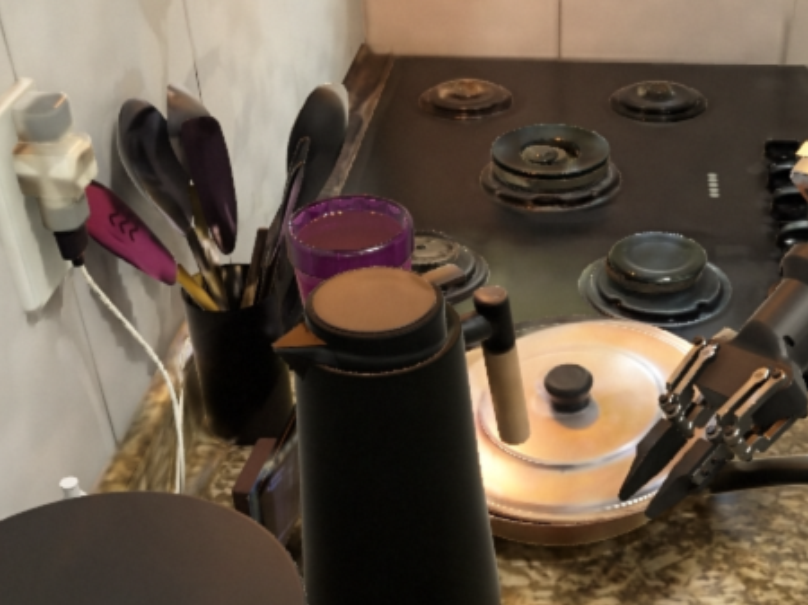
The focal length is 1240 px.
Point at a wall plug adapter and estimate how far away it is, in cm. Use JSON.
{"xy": [60, 160], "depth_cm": 75.9}
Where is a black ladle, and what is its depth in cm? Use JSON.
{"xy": [167, 187], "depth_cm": 98.8}
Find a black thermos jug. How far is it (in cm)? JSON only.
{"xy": [363, 573], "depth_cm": 80.9}
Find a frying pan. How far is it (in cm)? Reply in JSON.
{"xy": [753, 471], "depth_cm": 93.6}
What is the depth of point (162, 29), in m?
1.028
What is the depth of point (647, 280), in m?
1.240
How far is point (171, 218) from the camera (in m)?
0.965
